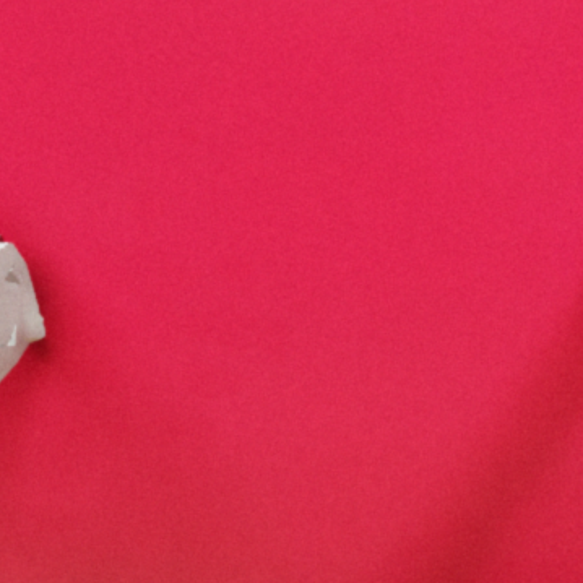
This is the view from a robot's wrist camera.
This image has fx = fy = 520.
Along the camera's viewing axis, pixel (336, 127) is 71 millimeters out.
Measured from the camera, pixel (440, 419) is 84 millimeters away.
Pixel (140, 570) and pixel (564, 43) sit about 113 millimeters from each other.
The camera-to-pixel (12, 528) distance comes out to 99 millimeters.
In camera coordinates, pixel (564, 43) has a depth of 65 millimeters.
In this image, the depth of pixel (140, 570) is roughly 101 millimeters.
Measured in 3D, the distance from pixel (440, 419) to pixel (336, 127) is 50 millimeters.
